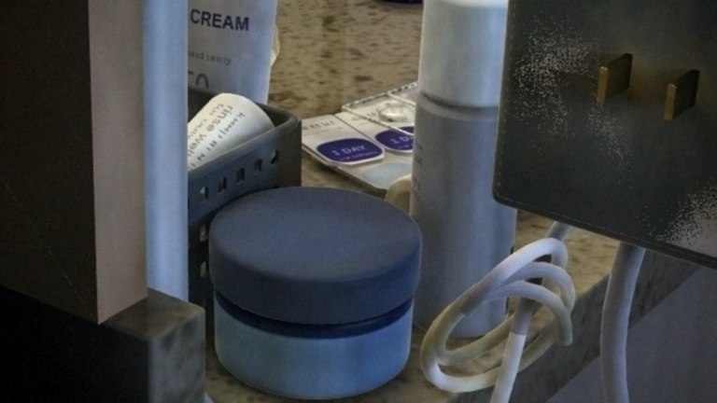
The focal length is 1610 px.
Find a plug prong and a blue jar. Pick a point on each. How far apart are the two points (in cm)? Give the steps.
Plug prong: pixel (618, 81), depth ≈ 28.2 cm
Blue jar: pixel (332, 255), depth ≈ 50.4 cm
Difference across the image ≈ 6.6 cm
Depth difference = 50.4 - 28.2 = 22.2 cm
Distance = √(difference across the image² + depth difference²) = √(6.6² + 22.2²) = 23.2 cm
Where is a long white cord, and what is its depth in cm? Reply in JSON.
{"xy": [612, 340], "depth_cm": 31.9}
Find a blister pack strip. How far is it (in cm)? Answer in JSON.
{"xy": [390, 108], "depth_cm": 71.8}
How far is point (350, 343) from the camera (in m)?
0.504
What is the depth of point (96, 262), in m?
0.382
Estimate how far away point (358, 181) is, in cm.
66.3
